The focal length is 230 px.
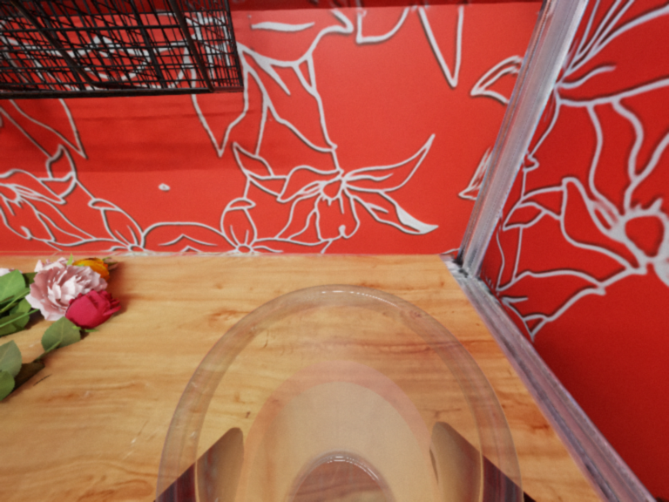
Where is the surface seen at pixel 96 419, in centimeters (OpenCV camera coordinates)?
(-22.9, 16.2, 21.7)

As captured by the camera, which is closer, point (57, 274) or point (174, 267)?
point (57, 274)

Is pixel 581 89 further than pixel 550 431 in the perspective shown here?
Yes

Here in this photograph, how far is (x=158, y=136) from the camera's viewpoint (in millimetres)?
365

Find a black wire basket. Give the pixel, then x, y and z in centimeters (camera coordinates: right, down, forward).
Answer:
[120,90], at (-20.0, -15.0, 21.1)

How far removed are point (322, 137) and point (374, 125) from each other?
3.23 inches

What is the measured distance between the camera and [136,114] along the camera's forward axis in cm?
34.9

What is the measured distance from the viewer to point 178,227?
450 mm

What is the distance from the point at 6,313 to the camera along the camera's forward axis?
310 mm

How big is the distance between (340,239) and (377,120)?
216mm

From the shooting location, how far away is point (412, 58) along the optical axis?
0.305 metres

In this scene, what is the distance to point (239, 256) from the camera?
1.491 feet

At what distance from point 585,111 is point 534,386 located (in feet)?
1.049

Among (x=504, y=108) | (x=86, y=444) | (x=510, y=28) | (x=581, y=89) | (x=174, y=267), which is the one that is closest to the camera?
(x=86, y=444)

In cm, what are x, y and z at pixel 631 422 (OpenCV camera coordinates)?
(28.5, 16.4, 21.6)

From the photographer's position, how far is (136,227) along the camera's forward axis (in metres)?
0.452

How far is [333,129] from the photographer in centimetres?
35.4

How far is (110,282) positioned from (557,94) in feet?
2.391

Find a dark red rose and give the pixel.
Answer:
(88, 313)
